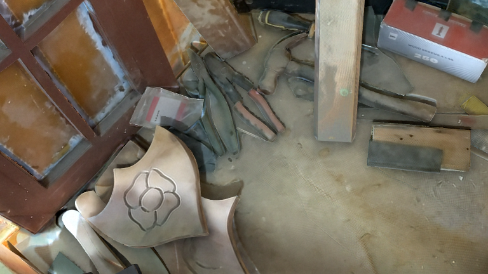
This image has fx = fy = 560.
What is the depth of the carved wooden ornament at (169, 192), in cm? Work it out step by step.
Actual size: about 17.0 cm
Edge pixels: (121, 243), (197, 164)
Size in the image = sqrt((197 - 121)^2 + (243 - 164)^2) = 110 px
Depth = focal length * actual size / size in the image = 560 * 17.0 / 110 = 86.5 cm
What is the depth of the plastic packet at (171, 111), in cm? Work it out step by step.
Actual size: about 11.2 cm
Edge pixels: (137, 103), (199, 118)
Size in the image = sqrt((199 - 137)^2 + (118 - 103)^2) = 64 px
Depth = focal length * actual size / size in the image = 560 * 11.2 / 64 = 98.0 cm
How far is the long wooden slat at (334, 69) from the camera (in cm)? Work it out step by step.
Actual size: about 7.0 cm
Edge pixels: (314, 69), (359, 71)
Size in the image = sqrt((359 - 314)^2 + (71 - 69)^2) = 45 px
Depth = focal length * actual size / size in the image = 560 * 7.0 / 45 = 87.1 cm
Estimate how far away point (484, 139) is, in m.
0.908
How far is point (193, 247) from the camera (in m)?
0.862
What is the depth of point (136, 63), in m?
0.873
